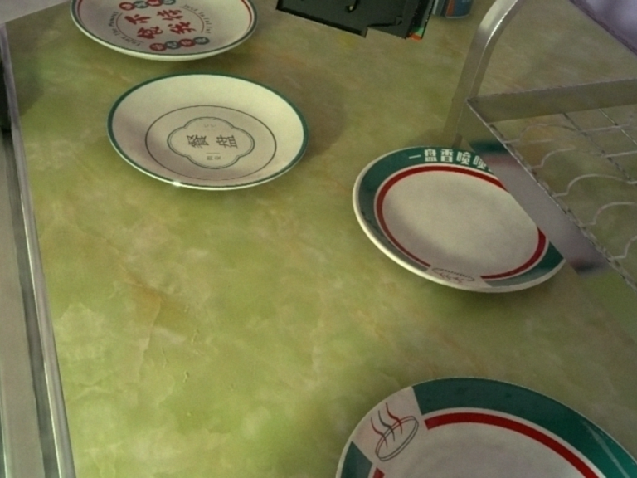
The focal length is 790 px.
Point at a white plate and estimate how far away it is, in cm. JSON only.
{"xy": [221, 122], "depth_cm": 74.0}
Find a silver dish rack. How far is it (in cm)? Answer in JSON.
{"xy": [493, 153], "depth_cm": 65.6}
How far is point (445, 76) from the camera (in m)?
0.86
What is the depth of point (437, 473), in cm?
48.5
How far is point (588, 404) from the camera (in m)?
0.54
